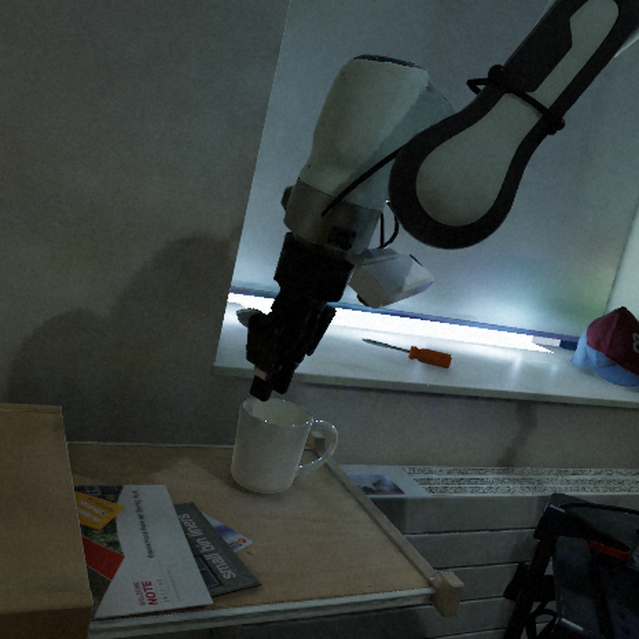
Tell me the distance from the viewpoint to the dark rectangular packet @ (x=219, y=566). Tell me briefly.

Looks like 669 mm.

Given the dark red baseball cap @ (x=638, y=348) and the white leaflet @ (x=153, y=579), return the one farther from the camera. Tell me briefly.

Farther: the dark red baseball cap

Estimate the camera's range to the white mug @ (x=264, y=451). Tell me briefly.

814 mm, roughly.

For this image, determine the depth of point (x=603, y=271). Tell me briefly.

Depth: 1847 mm.

Point (x=346, y=599): more than 400 mm from the lens or not?

Yes.

What is the depth value of point (x=32, y=292)? Answer in a sentence.

I'd say 915 mm.

